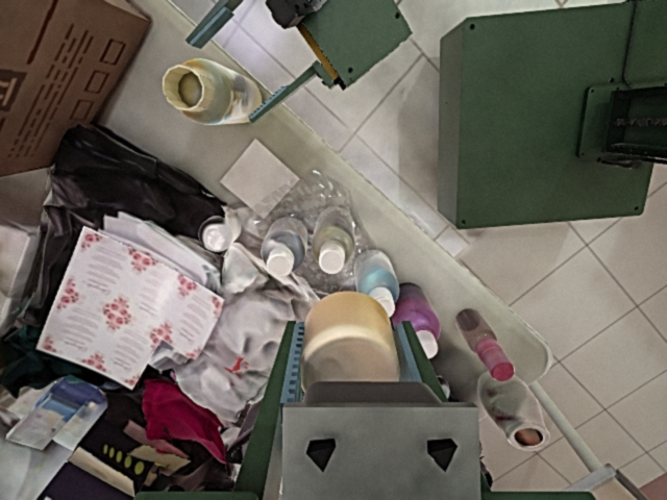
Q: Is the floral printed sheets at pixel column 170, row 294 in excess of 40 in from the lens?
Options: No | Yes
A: No
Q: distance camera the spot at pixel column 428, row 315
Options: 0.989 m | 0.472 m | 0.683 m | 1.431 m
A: 0.472 m
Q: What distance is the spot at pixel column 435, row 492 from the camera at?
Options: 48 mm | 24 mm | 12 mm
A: 48 mm
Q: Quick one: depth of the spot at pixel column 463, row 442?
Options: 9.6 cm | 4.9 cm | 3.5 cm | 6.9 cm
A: 4.9 cm
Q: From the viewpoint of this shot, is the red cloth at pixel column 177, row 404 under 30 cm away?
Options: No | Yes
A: No
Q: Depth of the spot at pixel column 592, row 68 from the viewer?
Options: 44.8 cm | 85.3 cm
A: 85.3 cm
